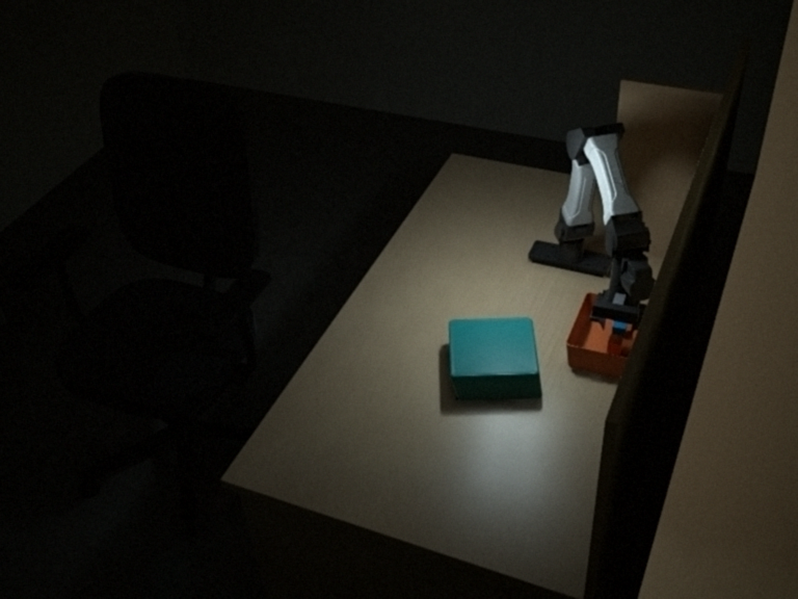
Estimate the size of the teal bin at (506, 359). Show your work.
Physical size: about 18.3 cm
Opposite edges: (450, 360), (536, 357)
Size in the image = sqrt((536 - 450)^2 + (360 - 357)^2) = 86 px
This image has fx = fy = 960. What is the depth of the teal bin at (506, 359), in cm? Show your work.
Depth = focal length * physical size / size in the image = 960 * 18.3 / 86 = 204.3 cm
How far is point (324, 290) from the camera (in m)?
3.507
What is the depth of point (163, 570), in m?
2.633
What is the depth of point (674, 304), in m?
1.860
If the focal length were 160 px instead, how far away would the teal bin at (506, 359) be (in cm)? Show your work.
Depth = focal length * physical size / size in the image = 160 * 18.3 / 86 = 34.0 cm
